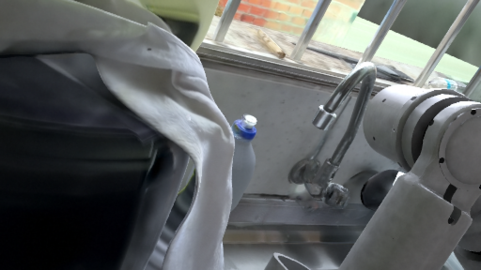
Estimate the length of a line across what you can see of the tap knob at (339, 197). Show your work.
Real span: about 3.7 cm
Edge pixels: (326, 191), (348, 202)
Span in pixels = sqrt((348 - 326)^2 + (202 - 191)^2) = 25 px
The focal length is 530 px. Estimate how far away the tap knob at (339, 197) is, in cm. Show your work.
Depth = focal length * real span / span in pixels = 530 * 3.7 / 25 = 78.4 cm
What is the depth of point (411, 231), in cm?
31.5
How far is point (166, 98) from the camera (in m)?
0.387
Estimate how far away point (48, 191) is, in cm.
30.6
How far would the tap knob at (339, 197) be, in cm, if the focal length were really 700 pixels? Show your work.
Depth = focal length * real span / span in pixels = 700 * 3.7 / 25 = 103.6 cm
